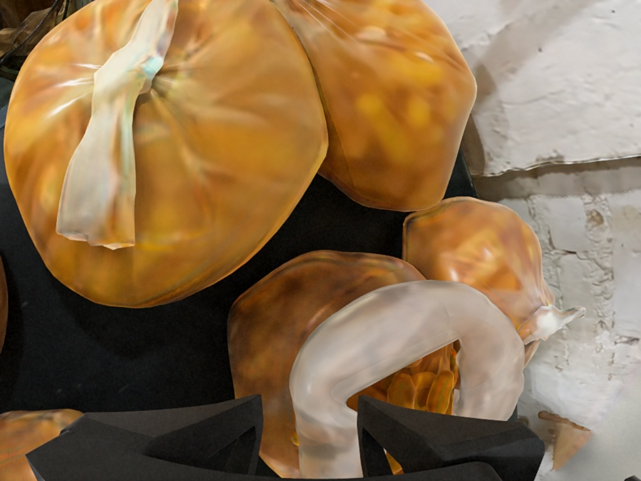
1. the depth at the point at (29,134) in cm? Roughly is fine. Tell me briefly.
Depth: 6cm.
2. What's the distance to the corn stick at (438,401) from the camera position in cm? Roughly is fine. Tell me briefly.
14cm from the camera.
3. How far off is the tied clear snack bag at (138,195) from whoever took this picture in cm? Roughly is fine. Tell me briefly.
8cm.
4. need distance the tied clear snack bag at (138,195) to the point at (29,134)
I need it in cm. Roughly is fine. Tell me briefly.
Close to 5cm.
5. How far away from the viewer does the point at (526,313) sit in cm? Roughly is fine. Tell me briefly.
Depth: 17cm.
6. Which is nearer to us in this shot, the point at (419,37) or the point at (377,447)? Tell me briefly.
The closer one is the point at (377,447).
